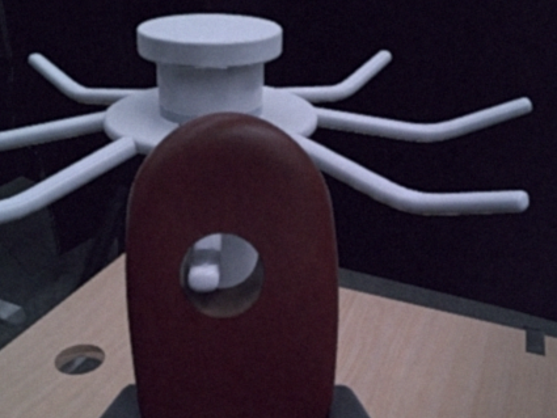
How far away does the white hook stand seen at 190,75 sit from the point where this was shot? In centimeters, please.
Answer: 11.6
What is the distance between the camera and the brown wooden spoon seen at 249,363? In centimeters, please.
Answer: 7.8
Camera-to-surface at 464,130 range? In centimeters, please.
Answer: 13.4
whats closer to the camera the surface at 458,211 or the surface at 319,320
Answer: surface at 319,320
